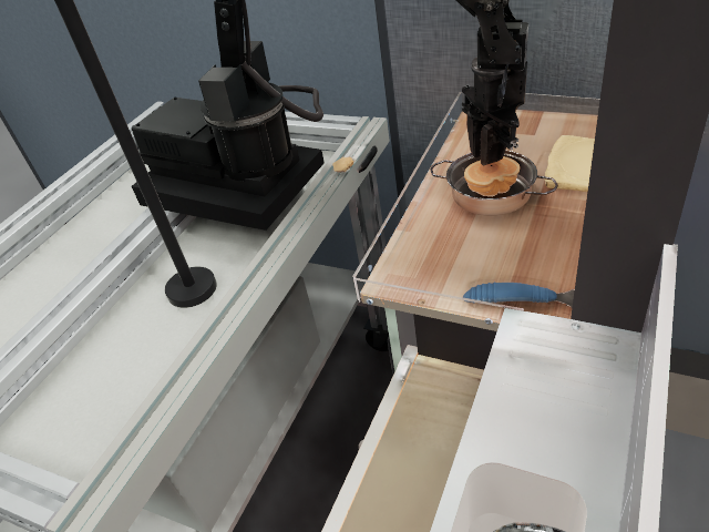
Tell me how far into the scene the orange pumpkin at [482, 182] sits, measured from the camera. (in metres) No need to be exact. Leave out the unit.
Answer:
0.65
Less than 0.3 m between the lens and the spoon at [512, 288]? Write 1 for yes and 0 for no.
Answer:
0
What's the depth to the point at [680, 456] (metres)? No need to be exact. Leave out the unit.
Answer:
0.96
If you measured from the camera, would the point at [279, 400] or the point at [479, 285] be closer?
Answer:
point at [479, 285]
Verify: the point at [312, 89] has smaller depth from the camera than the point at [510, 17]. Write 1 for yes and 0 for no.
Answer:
0
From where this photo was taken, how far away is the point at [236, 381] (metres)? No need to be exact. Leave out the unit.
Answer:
0.78
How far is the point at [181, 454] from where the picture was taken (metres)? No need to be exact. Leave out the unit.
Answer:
0.70
